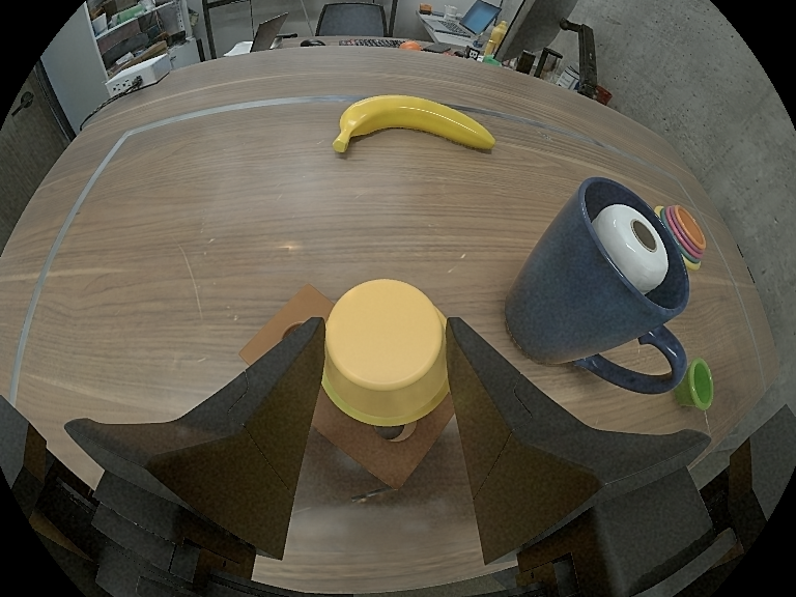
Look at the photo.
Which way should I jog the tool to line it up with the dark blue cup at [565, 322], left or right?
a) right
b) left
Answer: a) right
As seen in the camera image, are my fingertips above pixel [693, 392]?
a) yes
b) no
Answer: a) yes
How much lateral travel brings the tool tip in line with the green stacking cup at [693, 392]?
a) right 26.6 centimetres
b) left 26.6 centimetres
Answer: a) right 26.6 centimetres
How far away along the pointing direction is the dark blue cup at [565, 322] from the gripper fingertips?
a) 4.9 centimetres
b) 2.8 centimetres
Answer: b) 2.8 centimetres
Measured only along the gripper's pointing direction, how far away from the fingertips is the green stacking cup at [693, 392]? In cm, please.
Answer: 1.4 centimetres.
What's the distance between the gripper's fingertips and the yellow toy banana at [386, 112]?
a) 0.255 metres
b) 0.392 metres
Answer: a) 0.255 metres
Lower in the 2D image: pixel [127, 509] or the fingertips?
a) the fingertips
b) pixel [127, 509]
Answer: b) pixel [127, 509]
